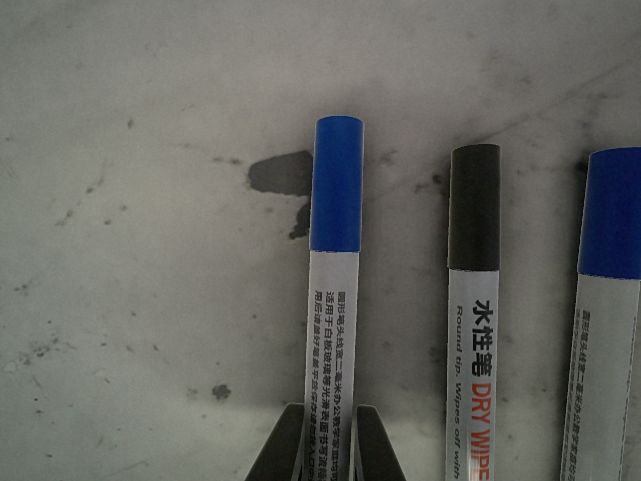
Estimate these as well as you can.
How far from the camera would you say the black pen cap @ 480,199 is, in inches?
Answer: It's about 3.4 inches away.
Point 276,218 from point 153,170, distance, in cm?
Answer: My estimate is 4.5 centimetres.
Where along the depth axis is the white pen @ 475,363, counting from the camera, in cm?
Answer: That's 8.8 centimetres.
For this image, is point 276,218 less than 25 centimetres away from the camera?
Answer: yes
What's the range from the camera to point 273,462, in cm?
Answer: It's about 6.6 centimetres away.
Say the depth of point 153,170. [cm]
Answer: I'd say 10.7 centimetres.
